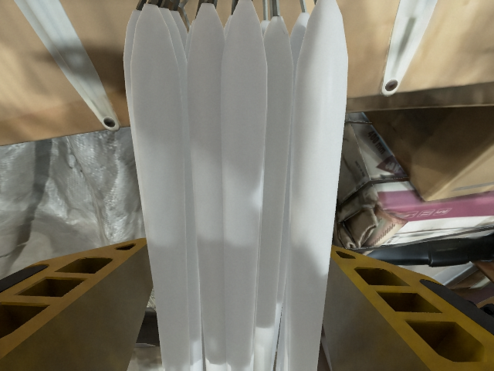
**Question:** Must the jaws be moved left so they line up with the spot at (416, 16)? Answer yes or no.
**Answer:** no

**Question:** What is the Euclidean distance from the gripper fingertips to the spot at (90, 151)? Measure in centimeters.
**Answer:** Approximately 16.9 cm.

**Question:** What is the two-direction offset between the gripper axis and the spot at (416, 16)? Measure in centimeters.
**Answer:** You'd move 9.7 cm right and 9.0 cm up.

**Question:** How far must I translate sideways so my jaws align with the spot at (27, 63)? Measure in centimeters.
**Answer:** That's 13.1 cm left.

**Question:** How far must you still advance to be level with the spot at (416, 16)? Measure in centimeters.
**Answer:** Roughly 8.7 cm ahead of the tips.

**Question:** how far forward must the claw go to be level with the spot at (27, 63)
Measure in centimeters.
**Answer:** That'd be 8.6 cm.

